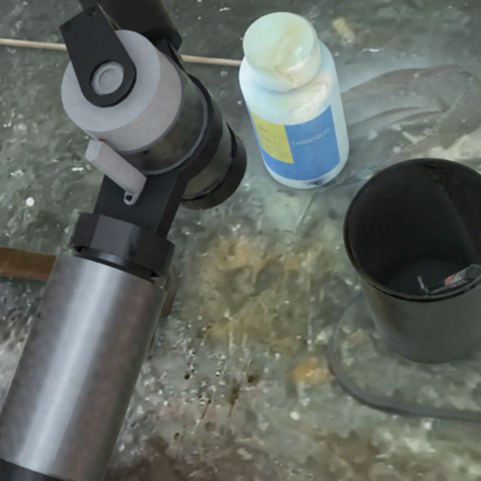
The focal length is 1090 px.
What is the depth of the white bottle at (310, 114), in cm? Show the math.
Real size ≈ 6.8 cm
Endpoints: (254, 127), (342, 107)
Apparent size = sqrt((342 - 254)^2 + (127 - 107)^2) = 90 px
Distance from the camera = focal length * real size / apparent size = 1090 * 6.8 / 90 = 82.4 cm
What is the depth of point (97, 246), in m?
0.598
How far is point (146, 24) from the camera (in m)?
0.706
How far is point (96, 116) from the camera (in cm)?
57.5
